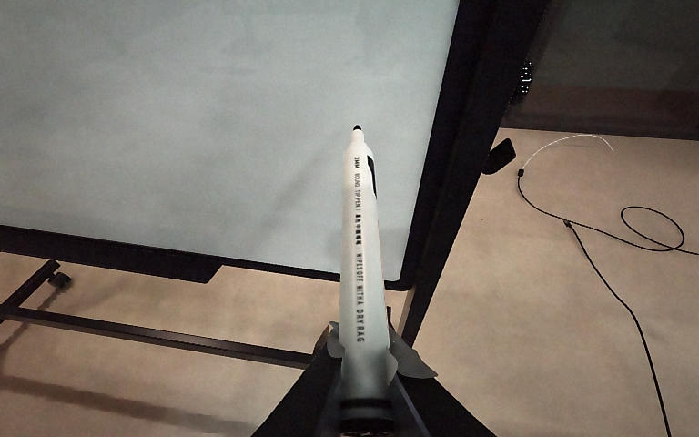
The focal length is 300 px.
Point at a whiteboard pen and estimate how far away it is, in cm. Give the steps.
Pixel: (357, 238)
Edge pixels: (340, 280), (384, 280)
Apparent size = 384 − 340 = 44 px
True size ≈ 1.4 cm
Depth = focal length × true size / apparent size = 300 × 1.4 / 44 = 9.5 cm
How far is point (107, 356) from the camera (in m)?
0.92
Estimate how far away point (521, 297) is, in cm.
105.5
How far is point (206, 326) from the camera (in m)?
0.99
